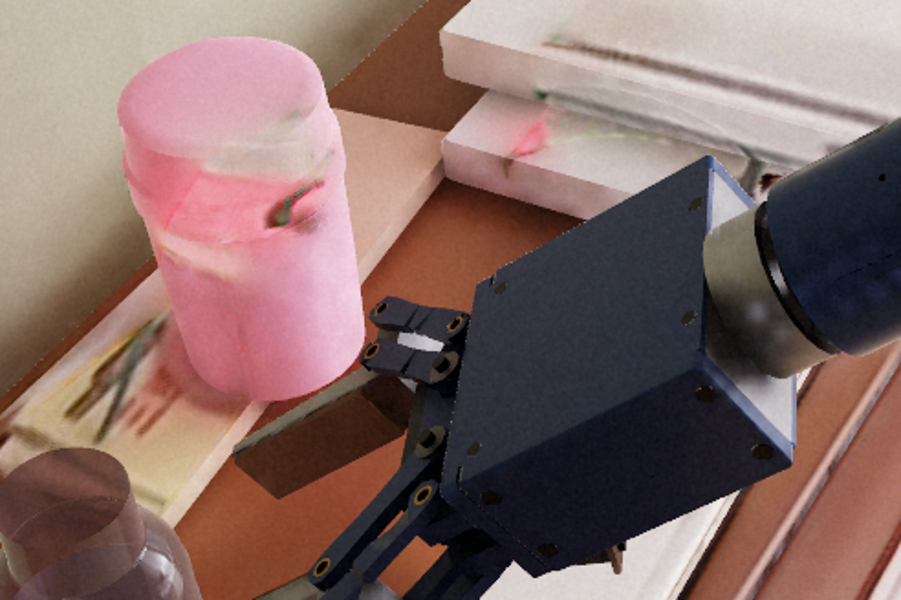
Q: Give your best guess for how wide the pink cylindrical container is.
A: ~7.5 cm.
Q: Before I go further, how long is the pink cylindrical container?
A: ~14.2 cm.
